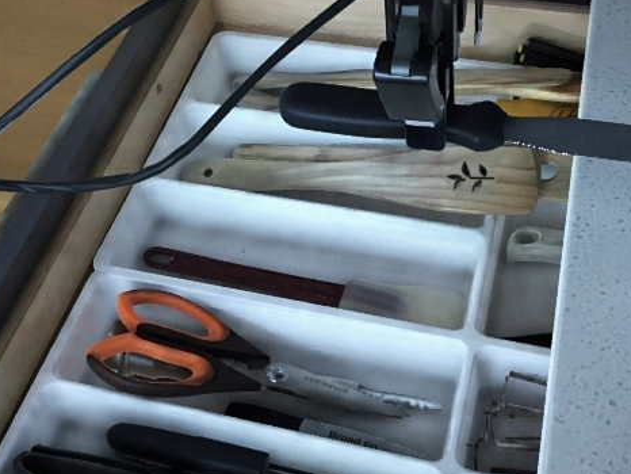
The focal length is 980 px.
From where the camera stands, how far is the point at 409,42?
1.514ft

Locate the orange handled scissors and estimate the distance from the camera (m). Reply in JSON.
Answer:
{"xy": [195, 348], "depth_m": 0.677}

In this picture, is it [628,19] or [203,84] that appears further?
[203,84]

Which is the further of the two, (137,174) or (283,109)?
(283,109)

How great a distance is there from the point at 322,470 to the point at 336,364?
0.088 metres

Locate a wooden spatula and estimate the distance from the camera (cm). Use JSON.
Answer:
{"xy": [419, 168], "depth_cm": 76.0}

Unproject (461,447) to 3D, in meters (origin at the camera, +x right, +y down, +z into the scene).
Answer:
(0.090, 0.131, 0.624)

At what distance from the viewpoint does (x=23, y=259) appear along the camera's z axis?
2.153 feet

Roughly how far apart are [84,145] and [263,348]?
19.8cm

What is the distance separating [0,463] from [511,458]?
32.5 cm

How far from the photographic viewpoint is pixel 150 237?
0.787 metres

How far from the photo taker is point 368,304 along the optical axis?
72.2 cm

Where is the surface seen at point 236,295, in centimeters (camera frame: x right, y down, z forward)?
(-5.6, 4.1, 69.5)

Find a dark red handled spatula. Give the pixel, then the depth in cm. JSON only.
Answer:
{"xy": [417, 299], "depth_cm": 72.8}

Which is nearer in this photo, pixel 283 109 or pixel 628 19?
pixel 283 109

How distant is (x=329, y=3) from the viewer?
868 mm

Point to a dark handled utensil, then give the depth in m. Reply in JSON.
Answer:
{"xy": [142, 442], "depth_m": 0.646}

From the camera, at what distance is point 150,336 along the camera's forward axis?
2.224 ft

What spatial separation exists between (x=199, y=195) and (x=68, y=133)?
4.47 inches

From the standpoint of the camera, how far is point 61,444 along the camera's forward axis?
673mm

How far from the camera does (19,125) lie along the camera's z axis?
2.007 meters
